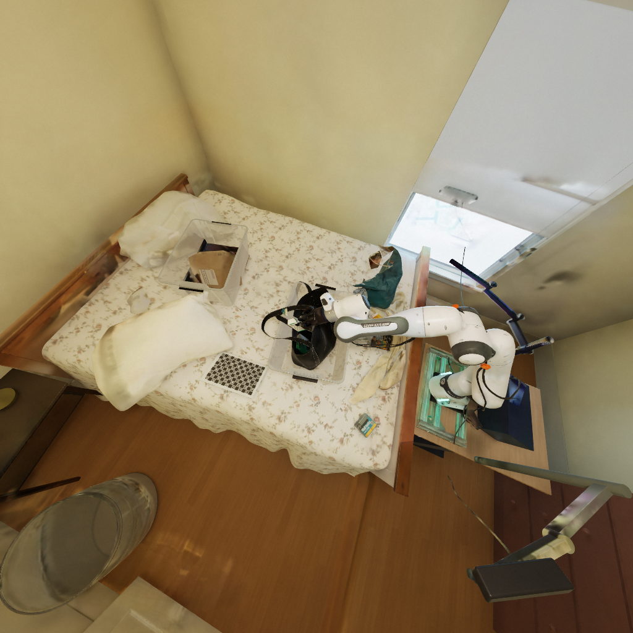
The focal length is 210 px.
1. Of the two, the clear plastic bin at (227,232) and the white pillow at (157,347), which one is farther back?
The farther one is the clear plastic bin.
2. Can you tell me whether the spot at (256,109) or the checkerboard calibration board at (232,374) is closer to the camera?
It's the checkerboard calibration board at (232,374).
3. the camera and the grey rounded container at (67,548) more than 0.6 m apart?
Yes
